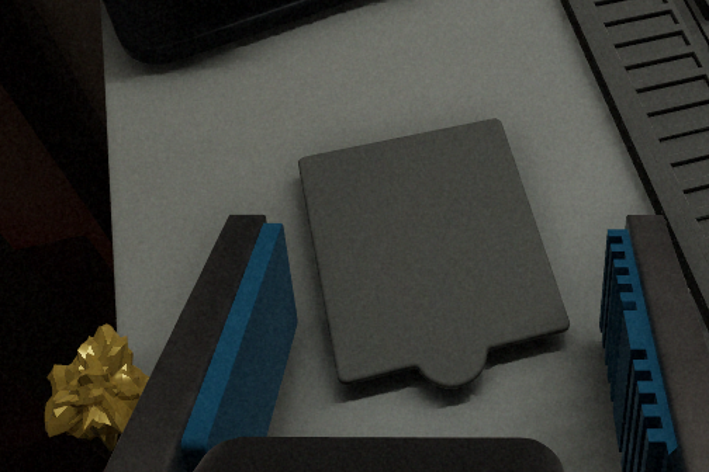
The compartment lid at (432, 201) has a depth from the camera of 16.7 cm.
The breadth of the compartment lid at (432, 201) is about 4.0 cm.
